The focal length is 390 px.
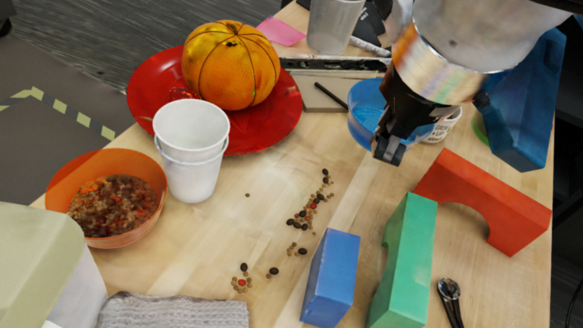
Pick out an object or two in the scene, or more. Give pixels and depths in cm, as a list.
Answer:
- blue rectangular block (331, 293): 35.4 cm
- orange bowl (69, 182): 43.0 cm
- orange pumpkin (246, 74): 51.1 cm
- red arch block (480, 189): 47.9 cm
- white cup (177, 124): 44.7 cm
- green arch block (397, 307): 35.7 cm

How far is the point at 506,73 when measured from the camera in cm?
26.8

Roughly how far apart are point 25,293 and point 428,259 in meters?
0.342

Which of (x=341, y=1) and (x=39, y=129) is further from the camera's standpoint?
(x=39, y=129)

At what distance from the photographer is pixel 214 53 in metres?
0.507

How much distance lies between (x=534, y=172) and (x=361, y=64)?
346mm

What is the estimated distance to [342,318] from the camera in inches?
16.44

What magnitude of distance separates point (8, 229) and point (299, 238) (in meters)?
0.300

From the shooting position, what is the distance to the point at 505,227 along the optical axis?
488 mm

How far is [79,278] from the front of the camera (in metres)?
0.288

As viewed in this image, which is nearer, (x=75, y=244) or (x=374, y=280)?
(x=75, y=244)

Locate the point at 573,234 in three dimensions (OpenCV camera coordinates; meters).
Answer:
(1.226, 0.306, 1.676)

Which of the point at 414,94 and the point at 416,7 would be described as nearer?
the point at 416,7

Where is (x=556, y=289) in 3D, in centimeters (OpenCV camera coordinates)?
(114.4, 54.3, 166.4)

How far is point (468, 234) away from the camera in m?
0.525

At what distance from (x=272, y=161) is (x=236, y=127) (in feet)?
0.254

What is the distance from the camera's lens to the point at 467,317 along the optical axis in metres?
0.445

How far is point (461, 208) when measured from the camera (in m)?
0.553
